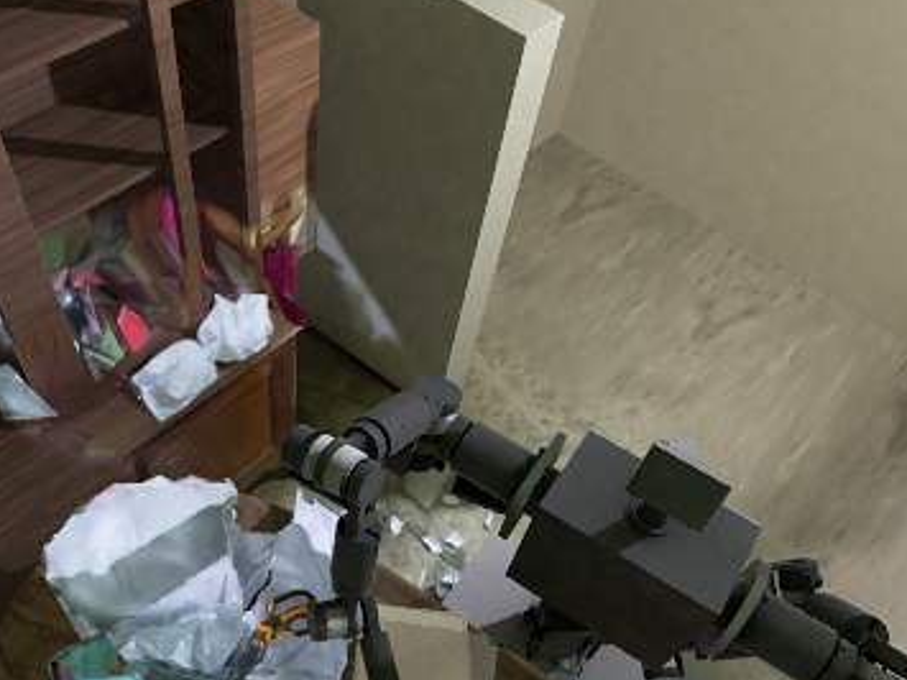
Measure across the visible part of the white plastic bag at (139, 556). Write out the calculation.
Actual size ≈ 34.4 cm
Edges: (49, 583), (239, 527)
Size in pixels = √((239 − 49)² + (583 − 527)²) = 198 px
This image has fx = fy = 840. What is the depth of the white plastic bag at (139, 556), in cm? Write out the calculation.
Distance from the camera = focal length × actual size / size in pixels = 840 × 34.4 / 198 = 145.9 cm
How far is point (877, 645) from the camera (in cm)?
118.0
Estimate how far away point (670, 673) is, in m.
1.524
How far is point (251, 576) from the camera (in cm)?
153.7
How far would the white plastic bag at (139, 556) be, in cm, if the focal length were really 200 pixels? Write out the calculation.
Distance from the camera = focal length × actual size / size in pixels = 200 × 34.4 / 198 = 34.7 cm
